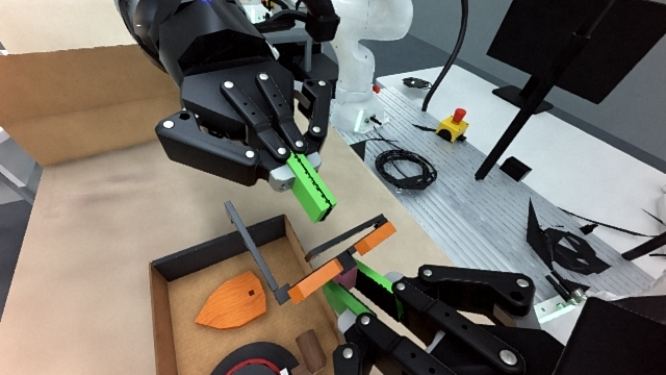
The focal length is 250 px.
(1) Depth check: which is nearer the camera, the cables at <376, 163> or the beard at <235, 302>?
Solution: the beard
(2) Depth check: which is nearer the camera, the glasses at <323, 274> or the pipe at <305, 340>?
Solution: the glasses
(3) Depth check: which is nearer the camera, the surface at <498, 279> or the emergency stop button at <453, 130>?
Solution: the surface at <498, 279>
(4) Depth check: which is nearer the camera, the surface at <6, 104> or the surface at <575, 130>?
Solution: the surface at <6, 104>
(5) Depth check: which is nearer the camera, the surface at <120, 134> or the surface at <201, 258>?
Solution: the surface at <201, 258>
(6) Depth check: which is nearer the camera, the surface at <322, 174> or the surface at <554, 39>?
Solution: the surface at <322, 174>
